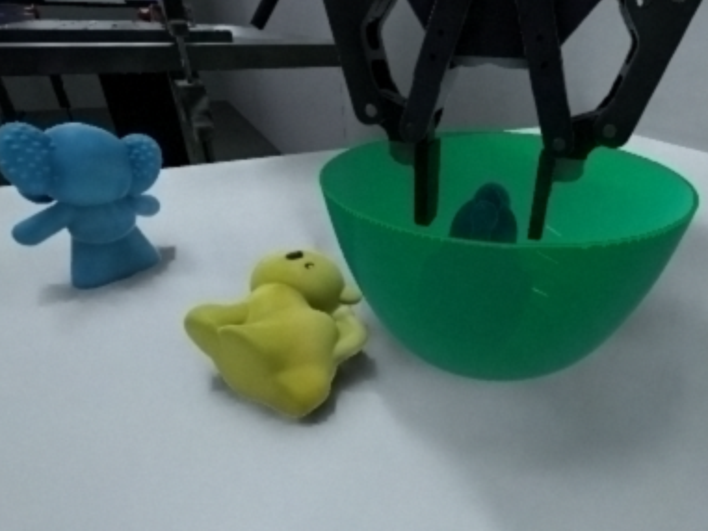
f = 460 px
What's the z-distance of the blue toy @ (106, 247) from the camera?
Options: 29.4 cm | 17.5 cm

29.4 cm

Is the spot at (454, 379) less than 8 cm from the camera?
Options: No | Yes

No

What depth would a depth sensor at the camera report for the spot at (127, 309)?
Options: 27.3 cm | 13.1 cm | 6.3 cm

27.3 cm

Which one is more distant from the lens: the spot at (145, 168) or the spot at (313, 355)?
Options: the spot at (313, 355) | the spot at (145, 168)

the spot at (145, 168)

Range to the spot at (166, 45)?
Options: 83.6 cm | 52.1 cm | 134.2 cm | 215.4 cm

52.1 cm

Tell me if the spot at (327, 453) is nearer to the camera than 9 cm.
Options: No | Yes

No

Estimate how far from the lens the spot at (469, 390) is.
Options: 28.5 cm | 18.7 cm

18.7 cm

